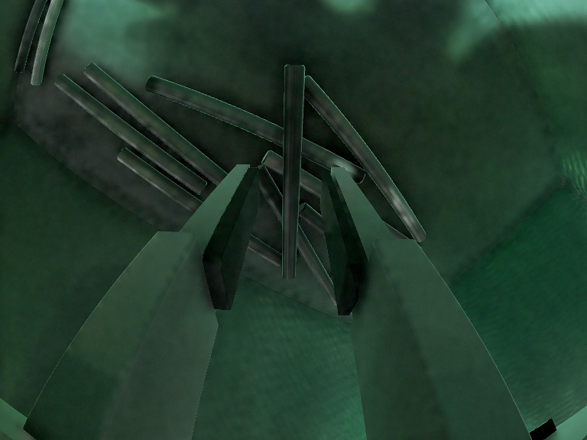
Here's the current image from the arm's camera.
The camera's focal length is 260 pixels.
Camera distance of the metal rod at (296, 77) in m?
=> 0.067m
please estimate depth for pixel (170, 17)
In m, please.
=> 0.063m
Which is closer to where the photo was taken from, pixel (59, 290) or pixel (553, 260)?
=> Pixel (59, 290)
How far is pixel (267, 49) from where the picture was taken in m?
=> 0.072m
